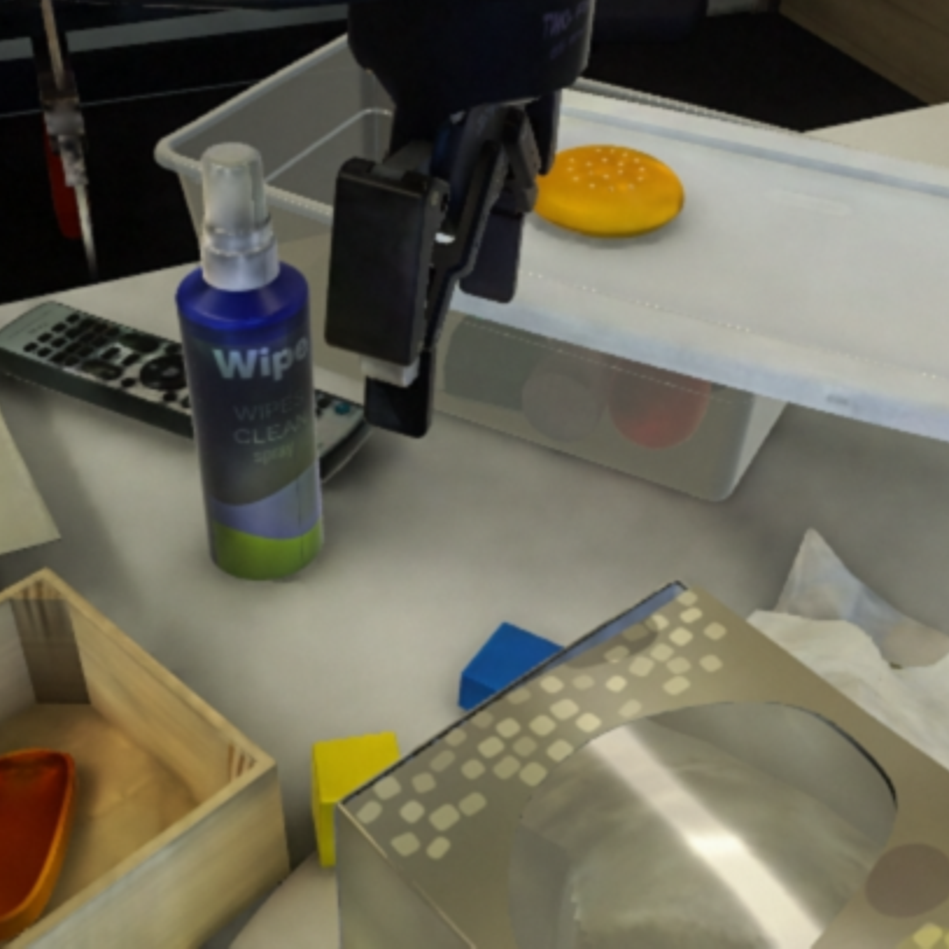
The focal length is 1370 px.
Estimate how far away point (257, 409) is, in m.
0.539
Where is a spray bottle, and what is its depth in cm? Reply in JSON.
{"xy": [241, 490], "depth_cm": 56.3}
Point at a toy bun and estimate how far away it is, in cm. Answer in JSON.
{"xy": [612, 206], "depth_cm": 60.9}
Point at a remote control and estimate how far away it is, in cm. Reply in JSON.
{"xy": [138, 371], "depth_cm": 68.1}
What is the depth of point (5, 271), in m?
2.191
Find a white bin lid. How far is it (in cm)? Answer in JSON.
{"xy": [775, 225], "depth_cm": 63.6}
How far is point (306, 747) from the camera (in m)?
0.523
